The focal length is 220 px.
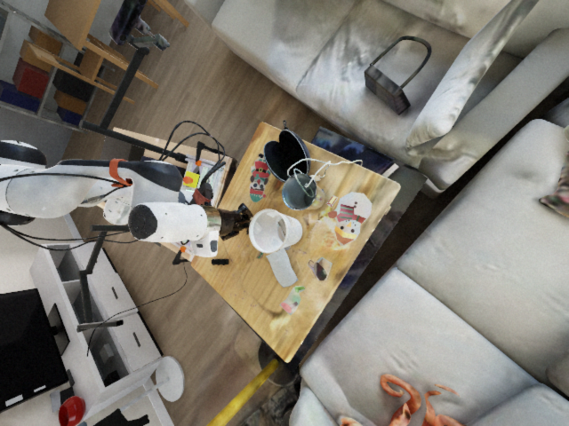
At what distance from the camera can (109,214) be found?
33.81 inches

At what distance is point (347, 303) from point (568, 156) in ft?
4.005

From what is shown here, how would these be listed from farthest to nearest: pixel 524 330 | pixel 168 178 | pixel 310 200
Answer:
1. pixel 524 330
2. pixel 310 200
3. pixel 168 178

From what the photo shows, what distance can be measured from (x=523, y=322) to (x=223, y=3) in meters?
2.605

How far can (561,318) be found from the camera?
0.769 metres

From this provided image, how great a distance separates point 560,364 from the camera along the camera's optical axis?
75.3cm

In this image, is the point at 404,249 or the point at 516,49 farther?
the point at 404,249

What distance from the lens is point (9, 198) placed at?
17.89 inches

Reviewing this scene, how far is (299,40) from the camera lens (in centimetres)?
139.4

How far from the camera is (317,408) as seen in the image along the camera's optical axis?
1.082 metres

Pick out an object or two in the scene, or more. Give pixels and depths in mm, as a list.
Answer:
- white translucent plastic container (271, 241): 658 mm
- pale curved rectangular sheet (280, 266): 675 mm
- orange curled toy (400, 420): 853 mm

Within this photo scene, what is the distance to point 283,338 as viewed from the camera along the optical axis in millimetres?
677

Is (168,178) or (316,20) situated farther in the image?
(316,20)

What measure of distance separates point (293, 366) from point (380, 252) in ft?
2.764

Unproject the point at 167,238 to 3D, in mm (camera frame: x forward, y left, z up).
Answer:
(449, 236, -51)

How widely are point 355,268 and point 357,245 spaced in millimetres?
567

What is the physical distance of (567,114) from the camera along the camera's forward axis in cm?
78.2

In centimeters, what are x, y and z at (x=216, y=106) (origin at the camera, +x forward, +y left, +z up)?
(217.9, 66.6, 104.9)
